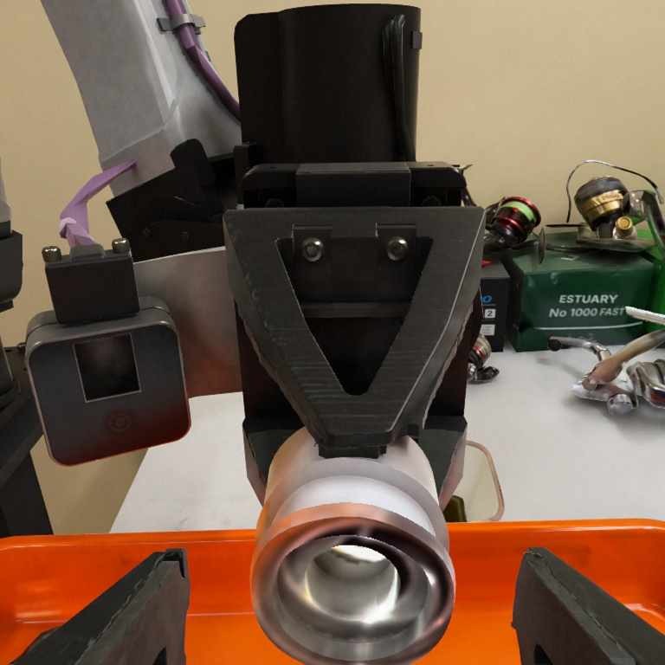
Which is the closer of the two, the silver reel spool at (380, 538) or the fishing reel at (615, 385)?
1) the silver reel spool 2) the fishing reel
1
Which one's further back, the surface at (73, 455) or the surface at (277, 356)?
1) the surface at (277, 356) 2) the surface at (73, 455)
2
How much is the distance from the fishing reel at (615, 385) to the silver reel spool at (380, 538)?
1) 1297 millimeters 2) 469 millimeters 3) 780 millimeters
2
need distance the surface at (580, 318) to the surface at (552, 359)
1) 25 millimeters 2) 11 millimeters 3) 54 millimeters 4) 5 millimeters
3
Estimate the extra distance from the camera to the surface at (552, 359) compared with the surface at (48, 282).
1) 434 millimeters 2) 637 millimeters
1
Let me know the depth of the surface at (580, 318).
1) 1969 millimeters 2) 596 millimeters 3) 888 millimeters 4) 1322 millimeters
2
